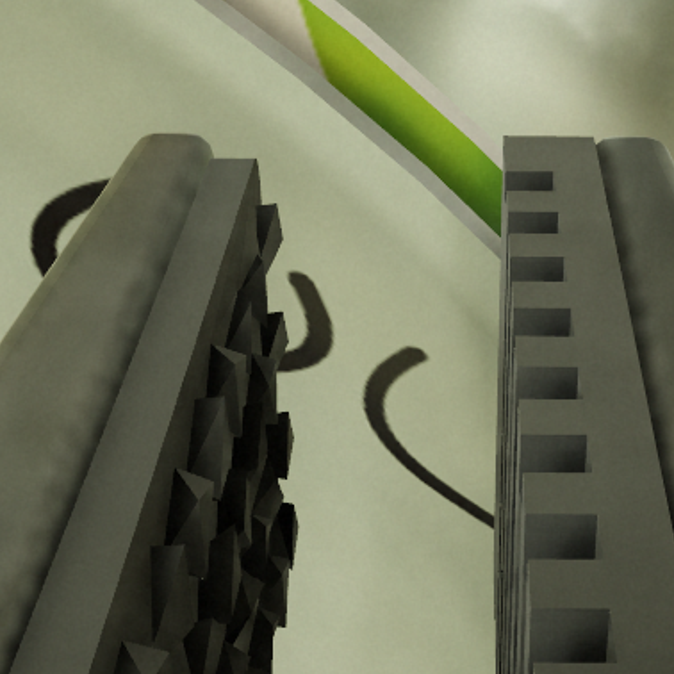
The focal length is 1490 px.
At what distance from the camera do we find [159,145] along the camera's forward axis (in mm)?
65

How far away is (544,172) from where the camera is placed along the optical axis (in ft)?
0.202

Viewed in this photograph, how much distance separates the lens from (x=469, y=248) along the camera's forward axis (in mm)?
95

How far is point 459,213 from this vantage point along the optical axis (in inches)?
3.68

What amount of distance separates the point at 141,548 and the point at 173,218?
1.9cm

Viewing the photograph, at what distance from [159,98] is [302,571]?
0.051m

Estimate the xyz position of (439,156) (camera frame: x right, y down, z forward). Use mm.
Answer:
(7, -12, 96)

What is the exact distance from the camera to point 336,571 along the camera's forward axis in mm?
131

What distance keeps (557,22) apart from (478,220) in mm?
24

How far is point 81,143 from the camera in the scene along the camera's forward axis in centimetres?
10.6

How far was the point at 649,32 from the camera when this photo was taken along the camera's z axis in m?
0.110

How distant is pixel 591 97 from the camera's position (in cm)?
11.3

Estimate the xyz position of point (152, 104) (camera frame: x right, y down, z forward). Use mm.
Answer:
(-12, -15, 97)

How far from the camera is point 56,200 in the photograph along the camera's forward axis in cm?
11.3

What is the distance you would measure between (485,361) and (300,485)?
30 mm

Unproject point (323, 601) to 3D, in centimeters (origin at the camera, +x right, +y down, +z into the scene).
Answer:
(-0.1, 2.4, 13.4)

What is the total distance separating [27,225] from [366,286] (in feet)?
0.096
